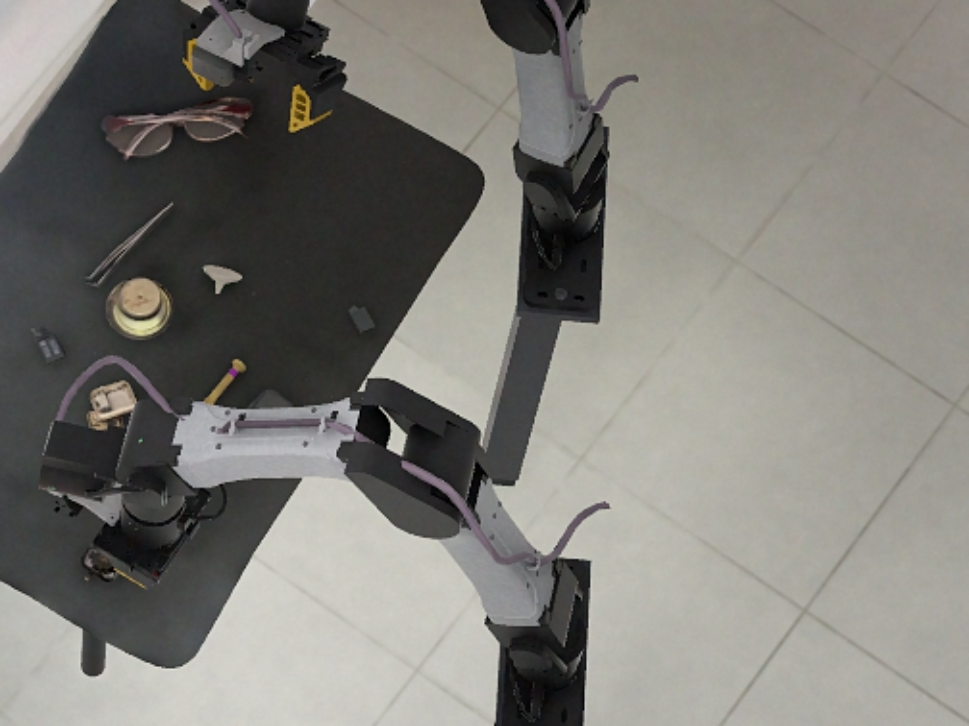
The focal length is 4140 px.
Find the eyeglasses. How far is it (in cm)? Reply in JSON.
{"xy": [122, 131], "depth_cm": 404.9}
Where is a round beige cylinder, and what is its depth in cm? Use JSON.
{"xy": [143, 312], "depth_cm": 393.7}
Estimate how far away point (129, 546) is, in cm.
372.0
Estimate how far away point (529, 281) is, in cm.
397.4
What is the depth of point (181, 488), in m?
3.574
